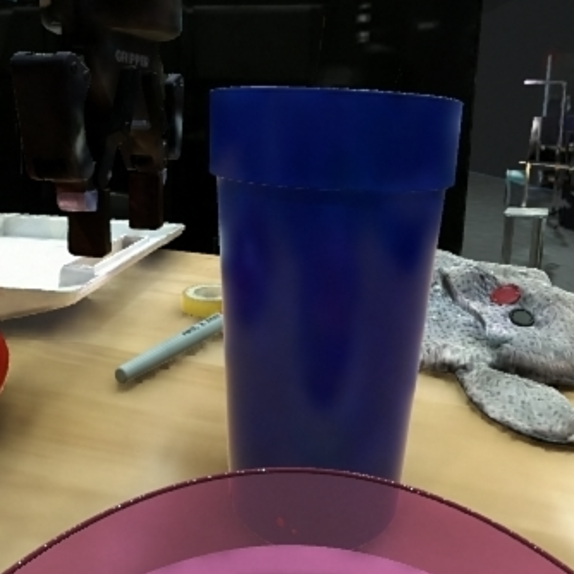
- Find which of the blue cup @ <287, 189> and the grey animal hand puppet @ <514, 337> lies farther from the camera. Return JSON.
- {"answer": "grey animal hand puppet"}
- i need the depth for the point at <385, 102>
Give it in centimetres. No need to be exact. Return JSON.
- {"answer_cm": 13}
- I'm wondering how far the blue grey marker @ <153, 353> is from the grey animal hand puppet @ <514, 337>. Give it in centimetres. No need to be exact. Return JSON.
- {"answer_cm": 21}
